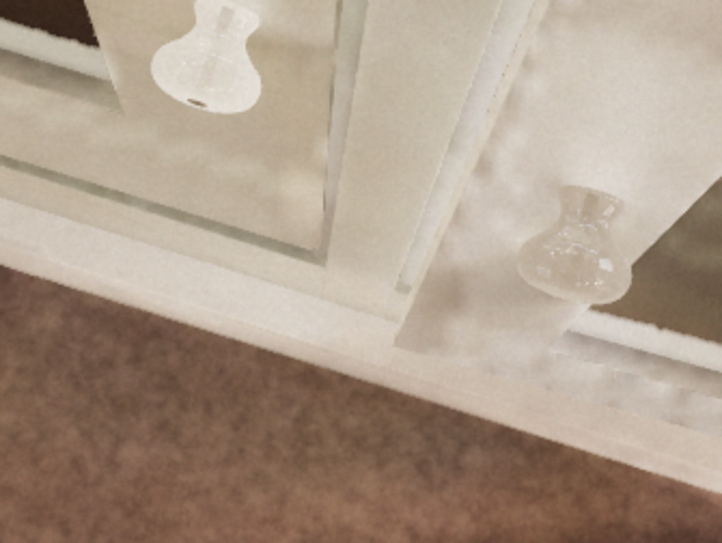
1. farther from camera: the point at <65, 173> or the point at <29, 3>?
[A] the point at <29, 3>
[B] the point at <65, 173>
[B]
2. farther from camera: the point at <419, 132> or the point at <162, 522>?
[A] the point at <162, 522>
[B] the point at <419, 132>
[A]
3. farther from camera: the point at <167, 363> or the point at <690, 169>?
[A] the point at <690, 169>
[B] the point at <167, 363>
[B]
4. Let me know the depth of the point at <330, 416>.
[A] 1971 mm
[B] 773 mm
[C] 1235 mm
[C]
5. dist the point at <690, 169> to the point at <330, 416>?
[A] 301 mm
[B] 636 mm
[B]
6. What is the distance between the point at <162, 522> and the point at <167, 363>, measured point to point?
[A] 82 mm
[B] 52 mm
[A]
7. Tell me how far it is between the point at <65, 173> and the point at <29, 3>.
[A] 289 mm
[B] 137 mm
[A]
